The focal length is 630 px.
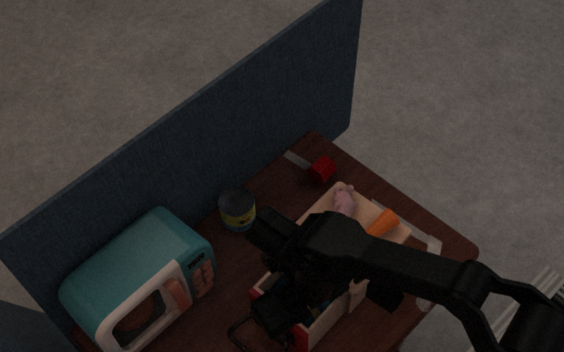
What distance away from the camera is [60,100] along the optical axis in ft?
7.366

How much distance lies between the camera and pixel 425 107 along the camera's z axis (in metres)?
2.190

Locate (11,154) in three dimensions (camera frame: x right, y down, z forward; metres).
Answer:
(-0.913, -0.071, 2.107)

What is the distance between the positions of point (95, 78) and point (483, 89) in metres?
1.398

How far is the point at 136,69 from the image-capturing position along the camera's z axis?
232.8cm

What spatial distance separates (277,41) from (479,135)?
130.0 cm

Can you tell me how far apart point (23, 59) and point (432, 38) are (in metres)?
1.542

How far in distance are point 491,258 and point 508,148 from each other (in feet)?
1.402

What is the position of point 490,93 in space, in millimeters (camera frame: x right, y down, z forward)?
(732, -288, 2221)

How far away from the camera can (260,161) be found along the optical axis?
3.919 ft

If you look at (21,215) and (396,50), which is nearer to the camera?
(21,215)

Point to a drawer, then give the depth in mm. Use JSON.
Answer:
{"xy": [307, 338], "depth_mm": 931}

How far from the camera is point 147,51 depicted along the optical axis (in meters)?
2.382

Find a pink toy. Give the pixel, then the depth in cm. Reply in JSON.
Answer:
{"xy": [347, 205], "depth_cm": 99.6}

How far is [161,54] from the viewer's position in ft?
7.777

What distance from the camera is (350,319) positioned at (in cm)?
102.7

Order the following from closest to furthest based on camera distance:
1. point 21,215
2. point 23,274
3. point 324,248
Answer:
point 324,248 < point 23,274 < point 21,215

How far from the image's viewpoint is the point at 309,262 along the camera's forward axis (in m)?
0.726

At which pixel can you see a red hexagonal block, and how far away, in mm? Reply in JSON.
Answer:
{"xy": [328, 168], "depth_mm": 1163}

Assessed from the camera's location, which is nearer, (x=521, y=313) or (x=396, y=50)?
(x=521, y=313)
